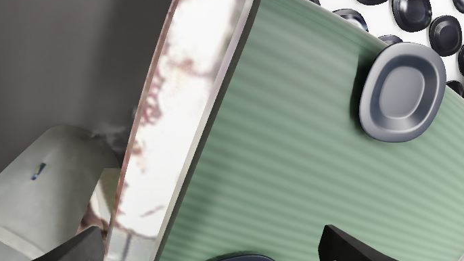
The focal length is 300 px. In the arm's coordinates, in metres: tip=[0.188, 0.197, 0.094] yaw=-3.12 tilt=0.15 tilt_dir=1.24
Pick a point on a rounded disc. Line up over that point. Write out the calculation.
Rounded disc: pixel (389, 108)
Going straight down, the gripper lands at: (217, 145)
Offset right in the image ≈ 0.102 m
Offset up in the image ≈ 0.028 m
Image right, in the arm's axes = (cos(yaw), sin(yaw)) = (cos(-3.12), sin(-3.12)) = (-1.000, -0.022)
Image up, in the arm's axes = (-sin(yaw), cos(yaw)) = (0.022, -1.000)
Move = offset right * image right + offset up * image up = 0.102 * (-1.000, -0.022) + 0.028 * (0.022, -1.000) = (-0.101, -0.030) m
Goal = tip + move = (0.188, 0.197) + (-0.101, -0.030) = (0.087, 0.167) m
Length of the move = sqrt((-0.101)^2 + (-0.030)^2) = 0.105 m
Lined up before the move (within 0.02 m)? 0.105 >= 0.02, so no
